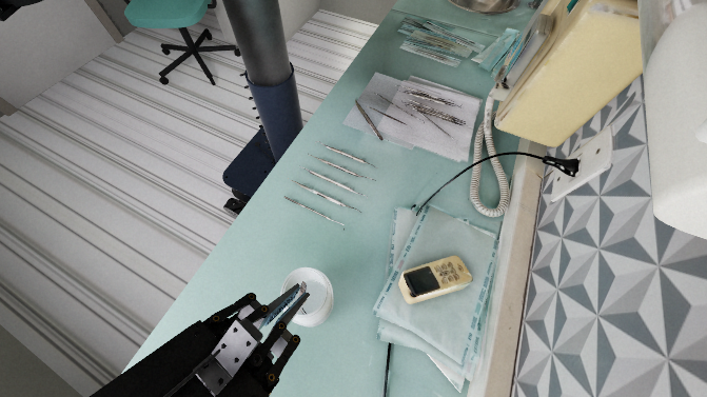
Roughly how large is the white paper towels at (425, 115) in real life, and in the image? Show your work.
Actual span ≈ 30.5 cm
Edge pixels: (358, 98), (473, 128)
Span in pixels = √((473 - 358)² + (128 - 98)²) = 119 px
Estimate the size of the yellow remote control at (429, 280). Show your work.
Actual span ≈ 12.2 cm
Edge pixels: (400, 289), (467, 269)
Span in pixels = √((467 - 400)² + (289 - 269)²) = 70 px
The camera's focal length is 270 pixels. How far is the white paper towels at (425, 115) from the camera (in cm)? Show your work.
Distance = focal length × actual span / span in pixels = 270 × 30.5 / 119 = 69.2 cm
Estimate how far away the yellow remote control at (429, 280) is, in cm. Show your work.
Distance = focal length × actual span / span in pixels = 270 × 12.2 / 70 = 47.1 cm
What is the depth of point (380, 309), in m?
0.449
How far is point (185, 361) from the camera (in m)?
0.222
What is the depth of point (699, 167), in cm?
14.2
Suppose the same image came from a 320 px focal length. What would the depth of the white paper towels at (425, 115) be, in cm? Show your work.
Distance = focal length × actual span / span in pixels = 320 × 30.5 / 119 = 82.0 cm
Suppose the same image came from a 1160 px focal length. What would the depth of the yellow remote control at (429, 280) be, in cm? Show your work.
Distance = focal length × actual span / span in pixels = 1160 × 12.2 / 70 = 202.2 cm
